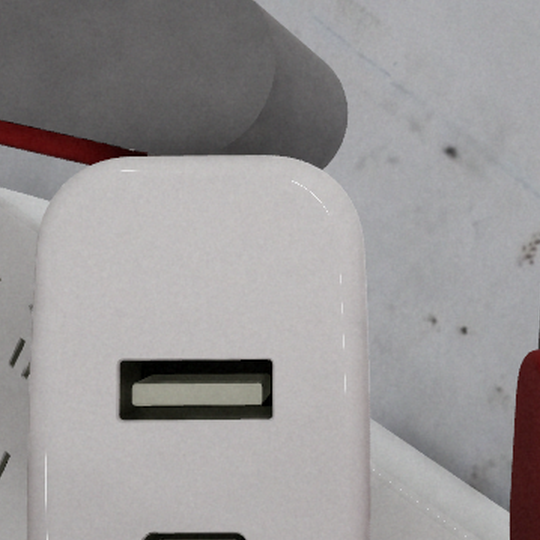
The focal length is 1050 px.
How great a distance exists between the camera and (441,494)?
206 millimetres

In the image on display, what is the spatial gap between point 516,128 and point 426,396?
6.3cm

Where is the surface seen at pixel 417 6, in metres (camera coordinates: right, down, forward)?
(0.036, -0.065, 0.253)

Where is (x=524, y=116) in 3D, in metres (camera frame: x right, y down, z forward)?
(0.057, -0.034, 0.230)

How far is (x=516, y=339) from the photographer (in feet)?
0.73

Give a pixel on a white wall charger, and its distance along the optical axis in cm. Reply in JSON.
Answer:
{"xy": [158, 274], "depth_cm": 8.8}

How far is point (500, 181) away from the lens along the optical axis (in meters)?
0.23

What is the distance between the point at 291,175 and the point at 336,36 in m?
0.19

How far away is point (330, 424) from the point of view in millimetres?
87

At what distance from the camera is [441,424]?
23.1 cm

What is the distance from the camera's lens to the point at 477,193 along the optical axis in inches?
9.22

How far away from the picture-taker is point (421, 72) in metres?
0.25

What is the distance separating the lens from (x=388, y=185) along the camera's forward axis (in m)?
0.25

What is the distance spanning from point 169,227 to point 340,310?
0.02 m

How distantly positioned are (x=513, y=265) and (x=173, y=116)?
13.6 cm
